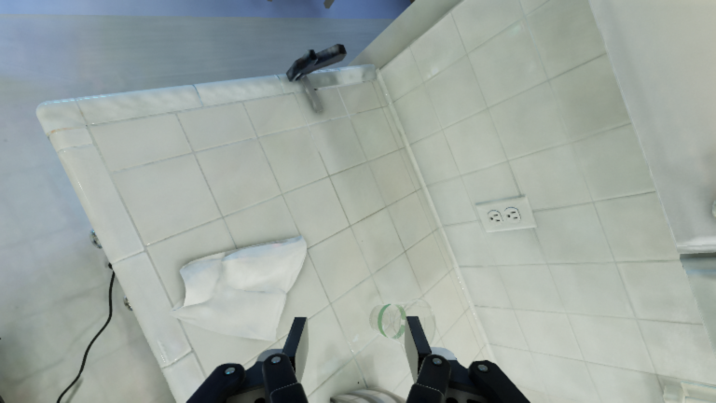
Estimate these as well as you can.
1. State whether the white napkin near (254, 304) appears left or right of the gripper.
Left
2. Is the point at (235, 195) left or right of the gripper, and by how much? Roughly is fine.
8 in to the left
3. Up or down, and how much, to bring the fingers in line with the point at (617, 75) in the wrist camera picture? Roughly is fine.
6 in up
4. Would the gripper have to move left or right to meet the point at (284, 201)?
Left
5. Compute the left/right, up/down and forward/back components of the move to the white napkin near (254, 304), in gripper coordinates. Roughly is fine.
6 in to the left, 6 in down, 12 in forward
